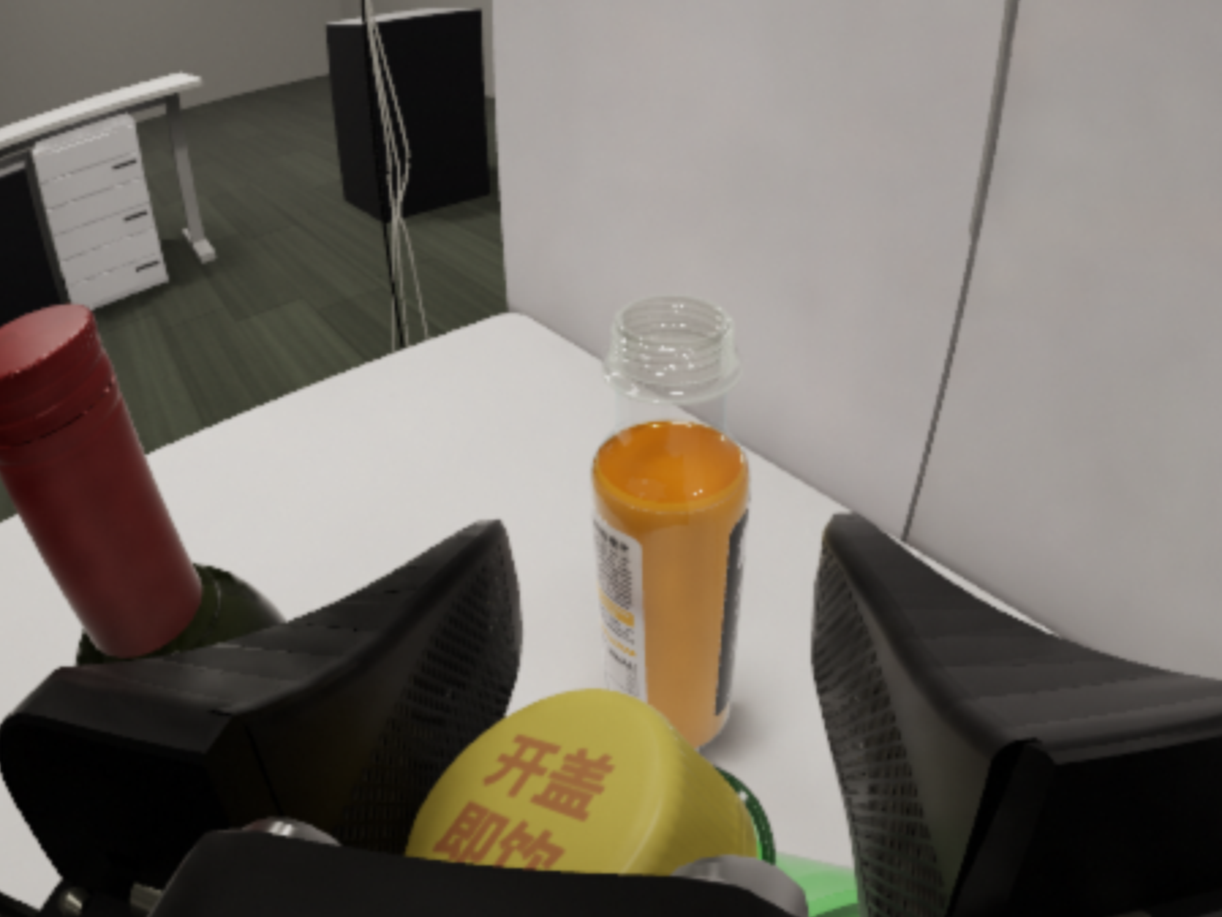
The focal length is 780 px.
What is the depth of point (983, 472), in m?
0.369
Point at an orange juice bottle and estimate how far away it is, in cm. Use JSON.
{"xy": [681, 629], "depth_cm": 25.9}
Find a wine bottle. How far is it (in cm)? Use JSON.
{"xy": [83, 526], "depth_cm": 10.8}
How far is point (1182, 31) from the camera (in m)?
0.222
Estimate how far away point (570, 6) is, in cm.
45.2
